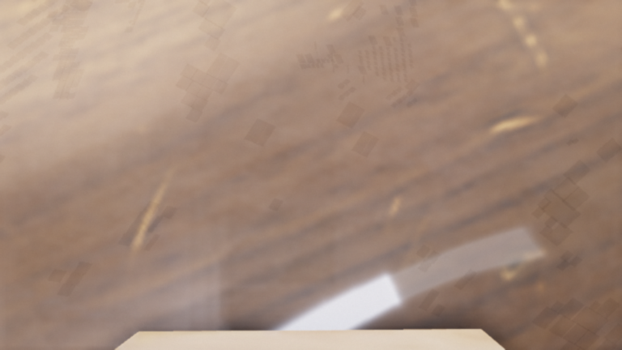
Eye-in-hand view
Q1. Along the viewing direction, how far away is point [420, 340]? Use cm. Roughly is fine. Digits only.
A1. 9

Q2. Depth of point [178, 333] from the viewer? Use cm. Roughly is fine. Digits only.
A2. 10

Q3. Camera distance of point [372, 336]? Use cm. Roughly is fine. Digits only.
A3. 10

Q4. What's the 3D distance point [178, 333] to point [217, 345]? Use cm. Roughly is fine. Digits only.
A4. 1

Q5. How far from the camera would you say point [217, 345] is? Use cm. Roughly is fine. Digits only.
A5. 9

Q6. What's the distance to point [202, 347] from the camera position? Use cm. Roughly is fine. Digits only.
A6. 9

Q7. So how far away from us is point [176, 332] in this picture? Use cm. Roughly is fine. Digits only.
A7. 10

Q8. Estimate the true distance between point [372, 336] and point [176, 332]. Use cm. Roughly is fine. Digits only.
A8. 3

